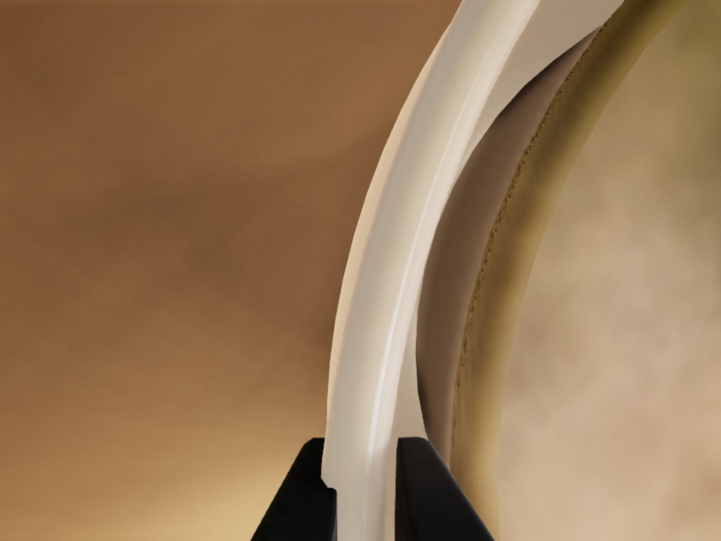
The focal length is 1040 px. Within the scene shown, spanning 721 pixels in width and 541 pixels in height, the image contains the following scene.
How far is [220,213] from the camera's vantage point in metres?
0.189

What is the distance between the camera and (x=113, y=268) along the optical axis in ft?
0.594

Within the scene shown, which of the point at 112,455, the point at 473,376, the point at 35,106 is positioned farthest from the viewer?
the point at 112,455

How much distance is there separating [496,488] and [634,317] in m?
0.028

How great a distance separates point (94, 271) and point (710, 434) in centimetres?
10.3

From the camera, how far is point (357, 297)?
9.0 cm

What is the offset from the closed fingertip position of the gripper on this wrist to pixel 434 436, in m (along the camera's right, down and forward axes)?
(0.010, 0.003, 0.050)

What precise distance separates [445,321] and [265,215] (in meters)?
0.057

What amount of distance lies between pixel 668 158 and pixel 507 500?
4.6 centimetres

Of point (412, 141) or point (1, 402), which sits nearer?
point (412, 141)

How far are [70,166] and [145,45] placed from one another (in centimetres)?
2.4

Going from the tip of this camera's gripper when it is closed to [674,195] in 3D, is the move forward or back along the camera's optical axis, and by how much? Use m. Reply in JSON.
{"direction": "forward", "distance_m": 0.021}

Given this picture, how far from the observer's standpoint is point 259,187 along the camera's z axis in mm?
191

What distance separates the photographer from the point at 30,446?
7.10 inches

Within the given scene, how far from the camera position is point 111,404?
186 mm

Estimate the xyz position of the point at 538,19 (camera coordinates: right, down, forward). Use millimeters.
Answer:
(26, -37, 155)

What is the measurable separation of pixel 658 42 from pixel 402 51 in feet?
0.269

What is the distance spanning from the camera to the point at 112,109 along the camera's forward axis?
0.175 meters

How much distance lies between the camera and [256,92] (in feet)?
0.613

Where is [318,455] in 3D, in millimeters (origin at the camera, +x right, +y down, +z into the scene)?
(-4, 18, 99)

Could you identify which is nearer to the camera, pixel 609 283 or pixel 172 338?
pixel 609 283

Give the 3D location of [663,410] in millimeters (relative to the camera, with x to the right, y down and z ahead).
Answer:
(40, 18, 136)

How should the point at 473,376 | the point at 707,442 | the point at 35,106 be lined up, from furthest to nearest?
the point at 35,106
the point at 707,442
the point at 473,376

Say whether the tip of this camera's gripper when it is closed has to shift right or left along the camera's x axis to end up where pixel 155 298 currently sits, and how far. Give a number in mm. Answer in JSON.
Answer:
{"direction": "left", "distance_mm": 37}

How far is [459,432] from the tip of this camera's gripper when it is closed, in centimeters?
1.8

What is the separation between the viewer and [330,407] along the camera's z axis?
92mm

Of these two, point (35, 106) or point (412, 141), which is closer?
point (412, 141)
